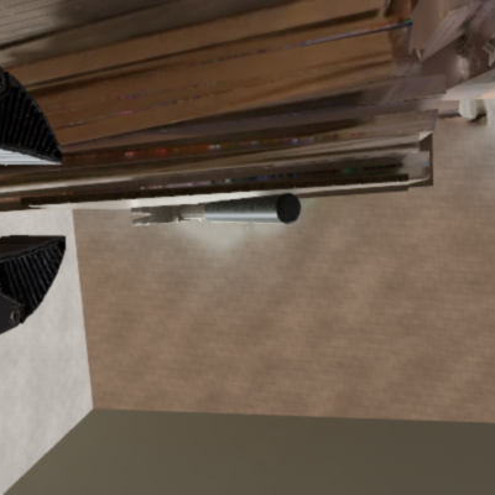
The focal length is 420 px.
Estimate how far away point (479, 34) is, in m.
0.519
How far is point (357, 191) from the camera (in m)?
1.109
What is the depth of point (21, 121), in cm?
15.0
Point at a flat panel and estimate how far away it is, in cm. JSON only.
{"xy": [229, 189], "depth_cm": 23.9}
